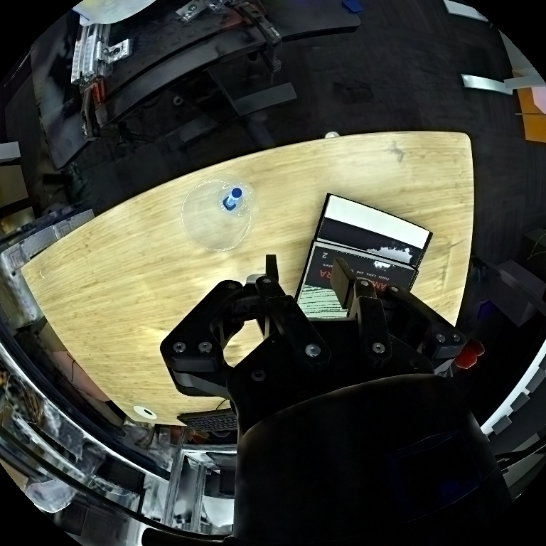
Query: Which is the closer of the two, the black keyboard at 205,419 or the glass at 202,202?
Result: the glass
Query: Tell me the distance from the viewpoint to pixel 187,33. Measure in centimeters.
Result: 18.0 centimeters
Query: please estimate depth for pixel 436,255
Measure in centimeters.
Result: 39.3 centimeters
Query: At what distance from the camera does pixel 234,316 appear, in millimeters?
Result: 122 millimeters
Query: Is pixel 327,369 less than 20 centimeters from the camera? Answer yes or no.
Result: yes
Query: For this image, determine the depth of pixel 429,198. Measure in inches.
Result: 13.5 inches
